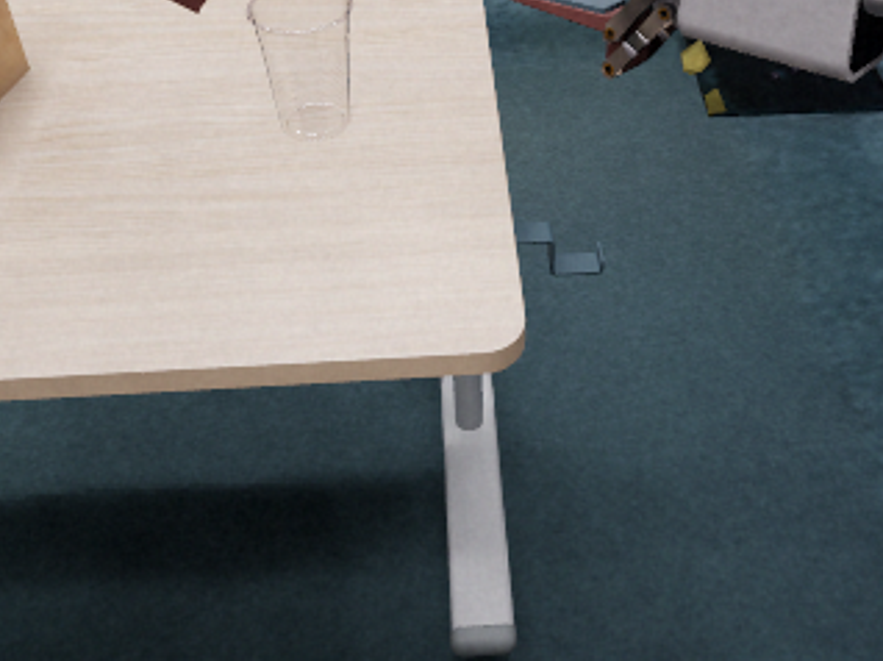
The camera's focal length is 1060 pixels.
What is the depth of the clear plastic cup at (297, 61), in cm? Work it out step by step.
Real span ≈ 5.7 cm
Endpoints: (263, 61), (349, 61)
Span in pixels = 349 - 263 = 86 px
Distance from the camera = focal length * real span / span in pixels = 1060 * 5.7 / 86 = 70.3 cm
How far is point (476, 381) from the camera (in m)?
1.284
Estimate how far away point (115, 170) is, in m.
0.719
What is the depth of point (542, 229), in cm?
70.9
